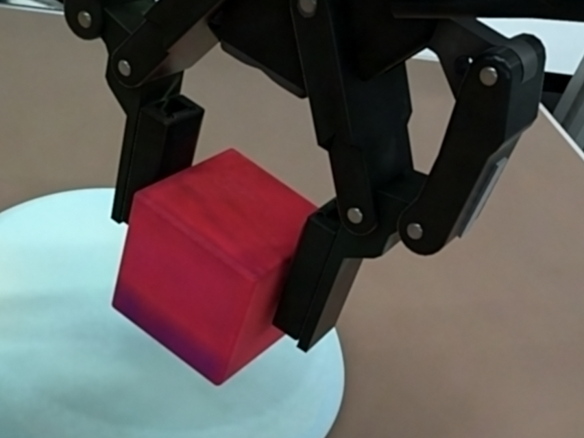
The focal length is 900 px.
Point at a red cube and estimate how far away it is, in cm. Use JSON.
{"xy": [193, 224], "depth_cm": 27.8}
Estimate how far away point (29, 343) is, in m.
0.345
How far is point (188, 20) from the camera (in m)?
0.247
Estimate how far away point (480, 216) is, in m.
0.574
